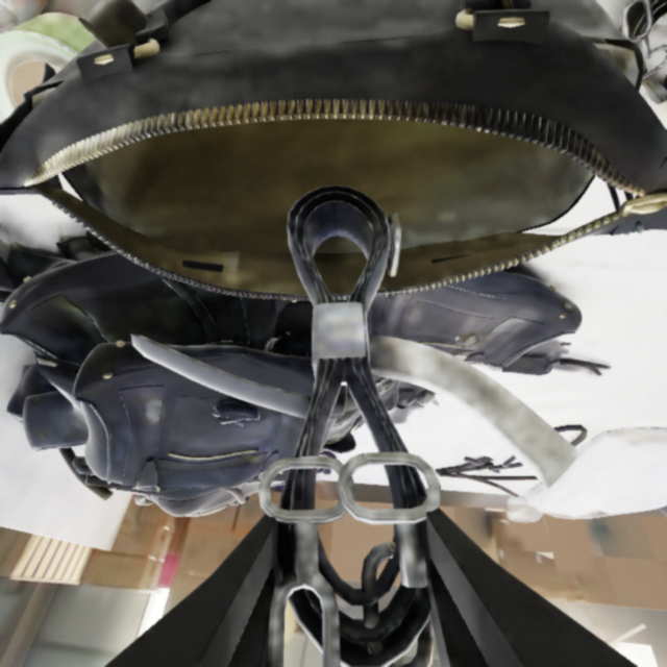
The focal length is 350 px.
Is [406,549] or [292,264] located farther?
[292,264]

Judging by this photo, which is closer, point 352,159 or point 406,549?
point 406,549

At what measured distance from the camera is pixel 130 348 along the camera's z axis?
0.360m

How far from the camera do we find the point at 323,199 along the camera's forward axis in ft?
0.572

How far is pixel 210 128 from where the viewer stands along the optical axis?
0.994 feet

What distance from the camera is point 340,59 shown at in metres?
0.130

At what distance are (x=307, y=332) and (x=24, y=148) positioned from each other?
1.069 feet

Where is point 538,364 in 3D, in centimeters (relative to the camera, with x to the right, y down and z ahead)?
(35.1, 5.3, 59.9)

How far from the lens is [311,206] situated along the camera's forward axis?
171mm

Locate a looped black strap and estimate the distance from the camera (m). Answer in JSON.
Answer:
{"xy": [331, 210], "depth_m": 0.173}

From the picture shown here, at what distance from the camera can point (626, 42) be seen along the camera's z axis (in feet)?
0.488

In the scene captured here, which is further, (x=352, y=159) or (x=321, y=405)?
(x=352, y=159)

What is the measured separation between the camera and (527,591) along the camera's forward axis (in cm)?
5.8

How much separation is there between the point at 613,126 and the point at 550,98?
0.099 feet

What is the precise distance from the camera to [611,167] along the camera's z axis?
14.0cm

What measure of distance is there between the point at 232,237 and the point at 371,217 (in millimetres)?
112

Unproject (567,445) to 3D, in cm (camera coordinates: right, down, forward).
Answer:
(8.3, 4.0, 12.5)

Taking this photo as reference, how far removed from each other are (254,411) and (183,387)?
8.4cm
